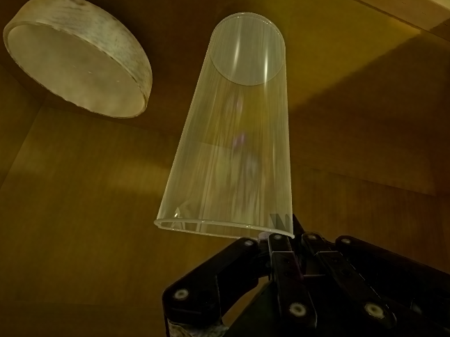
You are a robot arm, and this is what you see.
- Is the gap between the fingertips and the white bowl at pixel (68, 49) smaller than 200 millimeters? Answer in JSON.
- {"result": false}
